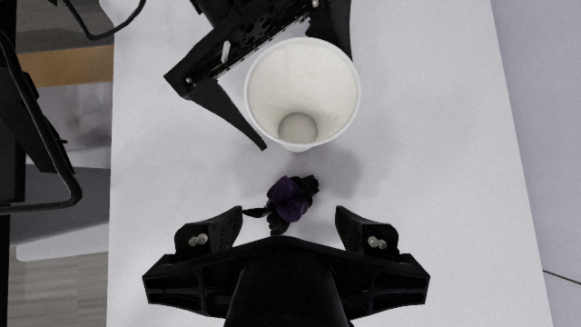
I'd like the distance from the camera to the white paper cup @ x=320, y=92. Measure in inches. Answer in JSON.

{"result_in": 7.3}

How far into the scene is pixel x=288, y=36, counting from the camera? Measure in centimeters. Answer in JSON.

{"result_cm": 25.9}

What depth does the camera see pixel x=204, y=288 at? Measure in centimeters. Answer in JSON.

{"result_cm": 9.9}

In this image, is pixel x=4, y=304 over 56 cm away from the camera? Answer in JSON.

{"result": false}

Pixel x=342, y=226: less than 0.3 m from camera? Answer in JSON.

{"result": true}

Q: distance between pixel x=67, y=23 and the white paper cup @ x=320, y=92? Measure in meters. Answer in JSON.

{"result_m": 1.839}

